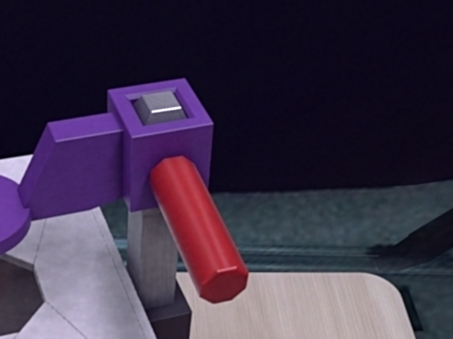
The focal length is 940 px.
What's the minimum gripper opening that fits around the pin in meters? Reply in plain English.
In reality, the pin is 0.015 m wide.
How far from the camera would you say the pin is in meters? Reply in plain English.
From the lens, the pin is about 0.275 m away.
